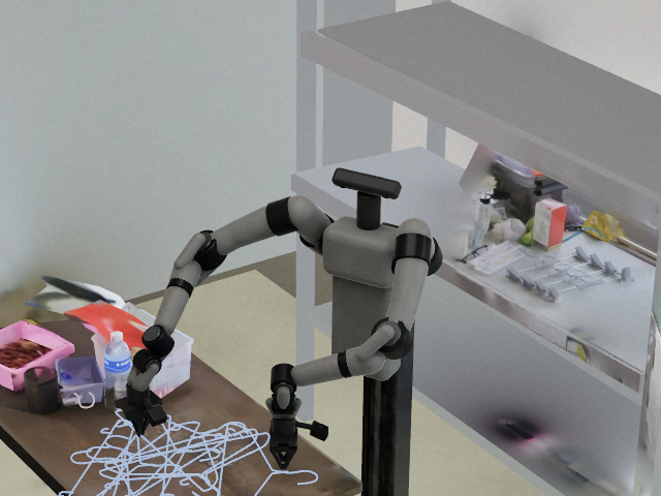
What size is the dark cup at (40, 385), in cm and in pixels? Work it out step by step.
Physical span ≈ 12.7 cm
Edges: (40, 365), (40, 413)
Apparent span = 413 − 365 = 48 px
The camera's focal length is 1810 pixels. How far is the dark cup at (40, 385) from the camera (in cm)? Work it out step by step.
Distance = focal length × physical span / apparent span = 1810 × 12.7 / 48 = 478.9 cm
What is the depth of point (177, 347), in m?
4.915
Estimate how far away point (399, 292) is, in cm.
428.4
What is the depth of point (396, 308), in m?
4.274
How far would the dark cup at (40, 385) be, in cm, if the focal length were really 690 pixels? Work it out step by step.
Distance = focal length × physical span / apparent span = 690 × 12.7 / 48 = 182.6 cm
